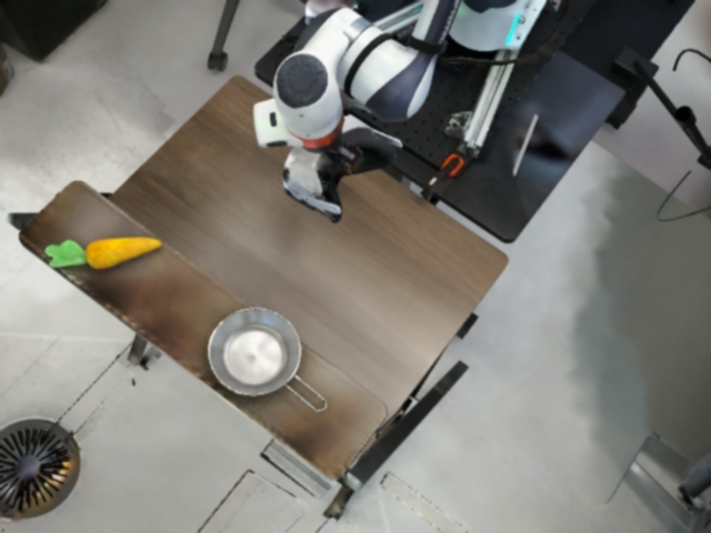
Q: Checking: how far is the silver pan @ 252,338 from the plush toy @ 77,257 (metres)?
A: roughly 0.30 metres
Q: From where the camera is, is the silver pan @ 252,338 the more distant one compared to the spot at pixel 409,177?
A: no
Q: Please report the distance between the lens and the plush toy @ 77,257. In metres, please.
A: roughly 1.42 metres
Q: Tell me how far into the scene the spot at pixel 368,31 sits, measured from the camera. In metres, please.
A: roughly 1.24 metres
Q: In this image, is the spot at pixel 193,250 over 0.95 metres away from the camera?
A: yes
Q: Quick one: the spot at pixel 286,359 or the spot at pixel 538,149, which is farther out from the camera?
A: the spot at pixel 538,149
